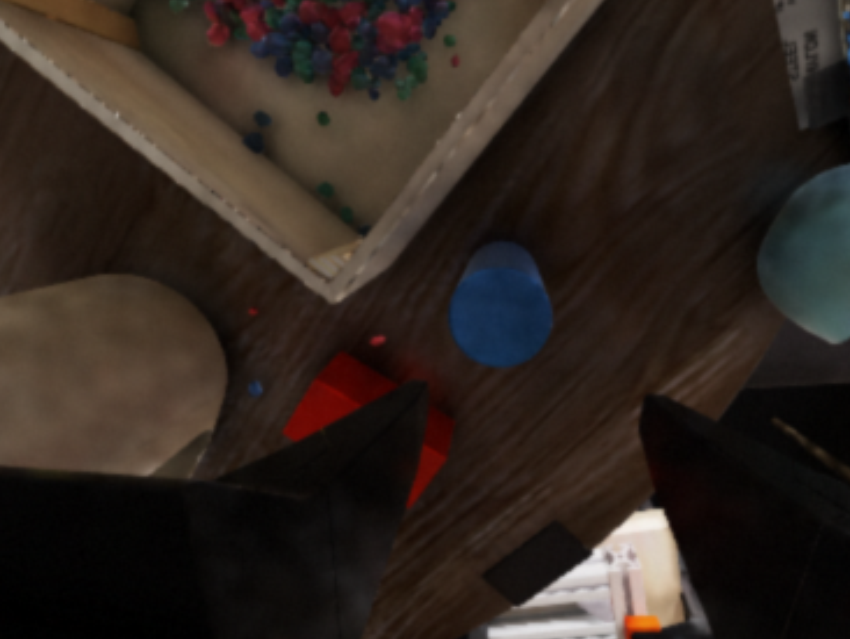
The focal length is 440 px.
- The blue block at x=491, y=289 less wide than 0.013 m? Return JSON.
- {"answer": false}
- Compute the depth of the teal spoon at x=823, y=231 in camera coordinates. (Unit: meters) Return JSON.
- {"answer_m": 0.129}
